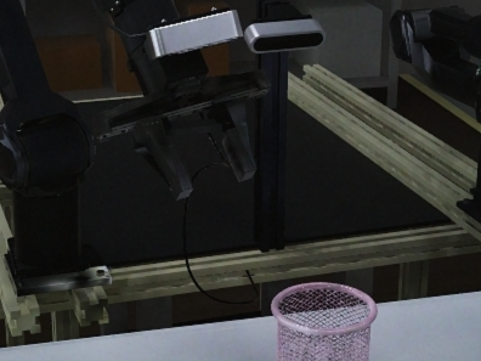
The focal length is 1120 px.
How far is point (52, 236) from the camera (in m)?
1.190
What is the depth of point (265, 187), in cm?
133.2
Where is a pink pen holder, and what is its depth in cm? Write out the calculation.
Position in the image: (300, 330)
Edge pixels: (276, 321), (373, 321)
Apparent size = 373 - 276 = 97 px
Actual size ~ 7.8 cm
Distance from the camera = focal length * actual size / apparent size = 1120 * 7.8 / 97 = 90.1 cm
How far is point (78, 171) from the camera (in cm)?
120.7
